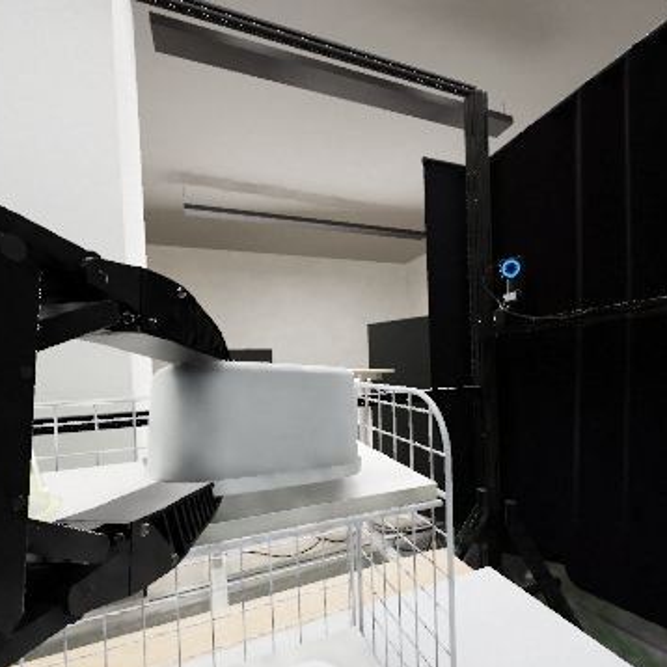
Estimate the white food container at column 196, row 435's real width, not how big it looks in the image. Write numbers in words. sixty millimetres
How far away from the viewer does the white food container at column 196, row 435 sit? Write numbers in words. one hundred sixty-one millimetres
How long is the white food container at column 196, row 435 please? Write numbers in words. one hundred seven millimetres
